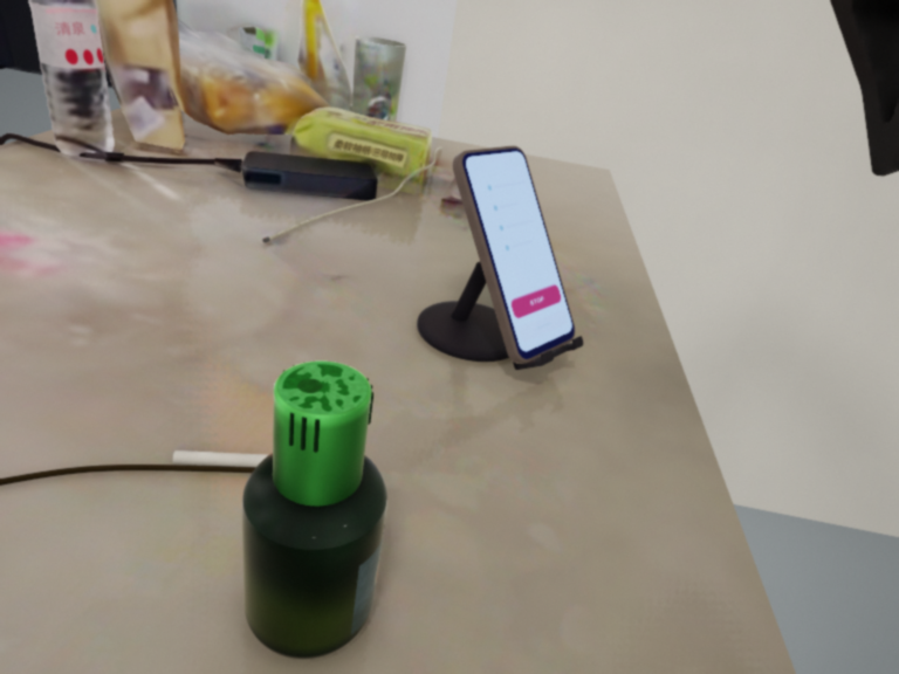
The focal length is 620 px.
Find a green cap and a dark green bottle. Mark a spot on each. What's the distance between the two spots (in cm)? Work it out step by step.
Green cap: pixel (318, 460), depth ≈ 23.0 cm
Dark green bottle: pixel (324, 548), depth ≈ 23.9 cm
Gap across the image ≈ 3.6 cm
Depth gap = 23.9 - 23.0 = 0.9 cm
Straight-line distance = sqrt(gap across the image^2 + depth gap^2) = sqrt(3.6^2 + 0.9^2) = 3.7 cm
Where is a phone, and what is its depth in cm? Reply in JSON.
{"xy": [529, 280], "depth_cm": 49.0}
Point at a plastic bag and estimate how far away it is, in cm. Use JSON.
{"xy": [242, 78], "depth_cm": 90.2}
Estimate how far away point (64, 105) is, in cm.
73.7
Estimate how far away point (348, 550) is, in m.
0.245
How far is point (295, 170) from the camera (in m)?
0.773
